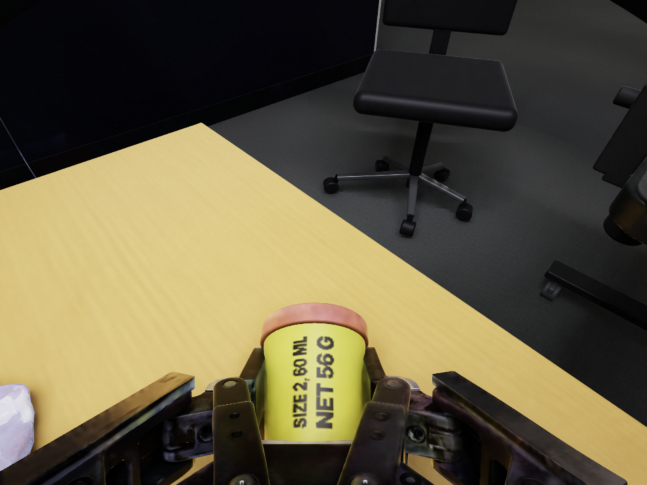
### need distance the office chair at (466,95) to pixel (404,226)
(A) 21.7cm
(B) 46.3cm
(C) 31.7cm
B

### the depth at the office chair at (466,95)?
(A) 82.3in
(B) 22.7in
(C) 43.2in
C

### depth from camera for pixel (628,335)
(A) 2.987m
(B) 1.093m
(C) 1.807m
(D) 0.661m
B

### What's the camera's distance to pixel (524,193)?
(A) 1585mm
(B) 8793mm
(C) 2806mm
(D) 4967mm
A

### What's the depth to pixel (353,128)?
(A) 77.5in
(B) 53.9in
A

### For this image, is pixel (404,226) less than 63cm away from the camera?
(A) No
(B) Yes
A

